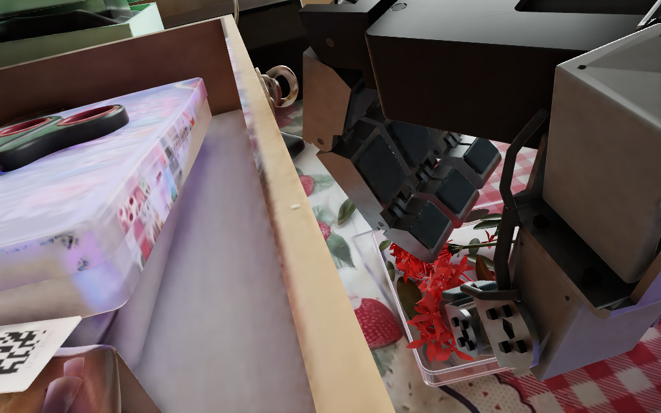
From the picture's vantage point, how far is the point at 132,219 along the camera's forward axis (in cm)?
12.4

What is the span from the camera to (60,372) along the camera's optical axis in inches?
4.07

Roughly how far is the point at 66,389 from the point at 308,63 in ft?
0.447

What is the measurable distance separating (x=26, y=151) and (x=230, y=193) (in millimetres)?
93

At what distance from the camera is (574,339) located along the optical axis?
11.0cm

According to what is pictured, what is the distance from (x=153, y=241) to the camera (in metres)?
0.140

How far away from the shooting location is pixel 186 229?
21.2 centimetres

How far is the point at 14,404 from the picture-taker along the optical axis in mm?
95

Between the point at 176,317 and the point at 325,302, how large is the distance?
116 millimetres

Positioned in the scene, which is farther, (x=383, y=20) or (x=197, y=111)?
(x=197, y=111)

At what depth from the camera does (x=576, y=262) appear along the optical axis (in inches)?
3.97

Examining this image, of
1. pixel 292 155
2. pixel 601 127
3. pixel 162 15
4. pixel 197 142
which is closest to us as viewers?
pixel 601 127

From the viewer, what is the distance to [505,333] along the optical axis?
127 mm

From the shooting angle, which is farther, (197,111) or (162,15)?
(162,15)

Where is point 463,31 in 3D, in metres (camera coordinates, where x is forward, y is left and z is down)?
(0.124, -0.038, -0.050)

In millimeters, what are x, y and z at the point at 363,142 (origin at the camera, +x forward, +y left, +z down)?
(217, -16, -32)

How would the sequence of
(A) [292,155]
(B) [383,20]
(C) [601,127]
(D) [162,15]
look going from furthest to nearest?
(D) [162,15]
(A) [292,155]
(B) [383,20]
(C) [601,127]

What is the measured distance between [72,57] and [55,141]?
15.5 cm

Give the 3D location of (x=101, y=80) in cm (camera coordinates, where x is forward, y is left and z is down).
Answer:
(31.1, 16.5, -9.1)

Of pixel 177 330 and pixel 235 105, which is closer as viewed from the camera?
pixel 177 330

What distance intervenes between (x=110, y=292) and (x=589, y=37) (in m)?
0.137

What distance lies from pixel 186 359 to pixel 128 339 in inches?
0.82

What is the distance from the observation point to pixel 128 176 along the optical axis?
13.0 centimetres
